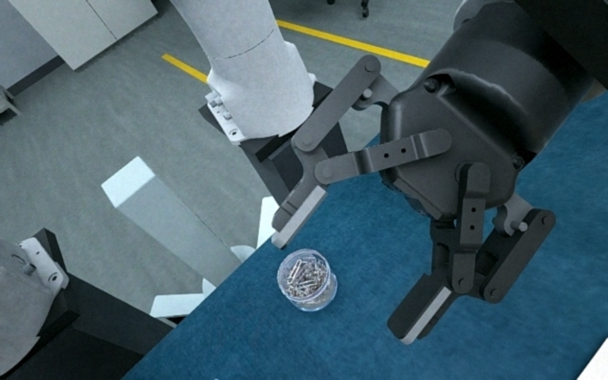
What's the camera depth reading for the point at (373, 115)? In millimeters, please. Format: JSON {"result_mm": 1629}
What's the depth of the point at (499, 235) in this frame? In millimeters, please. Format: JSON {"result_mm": 205}
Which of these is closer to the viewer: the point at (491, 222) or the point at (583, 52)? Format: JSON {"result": "point at (583, 52)"}
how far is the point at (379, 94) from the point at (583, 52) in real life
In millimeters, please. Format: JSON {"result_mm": 84}
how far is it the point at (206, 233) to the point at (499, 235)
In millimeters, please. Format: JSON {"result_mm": 594}
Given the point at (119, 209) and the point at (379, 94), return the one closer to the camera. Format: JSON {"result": "point at (379, 94)"}
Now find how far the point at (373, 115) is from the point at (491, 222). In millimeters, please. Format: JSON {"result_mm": 1300}
